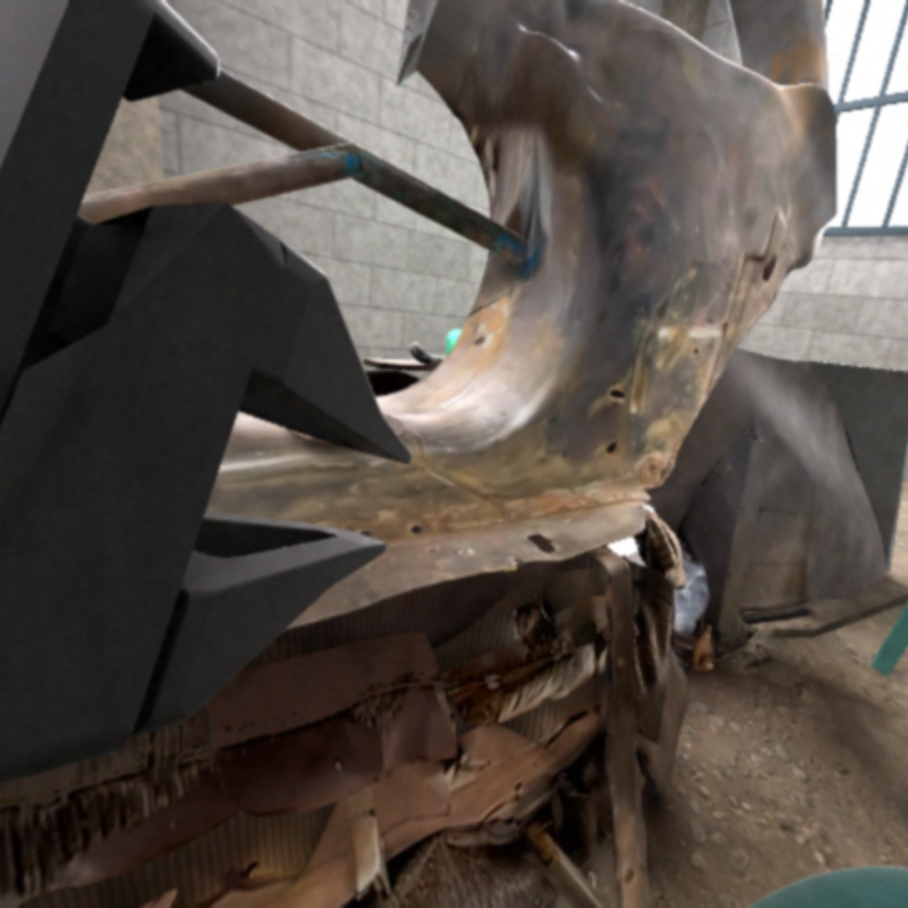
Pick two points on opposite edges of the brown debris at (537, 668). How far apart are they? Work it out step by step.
True span ≈ 7.7 cm
Edges: (521, 637), (554, 699)
Span in pixels = √((554 - 521)² + (699 - 637)²) = 70 px
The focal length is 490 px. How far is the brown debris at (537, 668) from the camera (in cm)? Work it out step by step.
Distance from the camera = focal length × true span / span in pixels = 490 × 7.7 / 70 = 53.9 cm
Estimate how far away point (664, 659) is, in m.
0.680
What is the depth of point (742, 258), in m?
0.493
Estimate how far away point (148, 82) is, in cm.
6.1
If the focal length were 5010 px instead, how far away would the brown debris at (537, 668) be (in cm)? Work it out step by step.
Distance from the camera = focal length × true span / span in pixels = 5010 × 7.7 / 70 = 551.1 cm
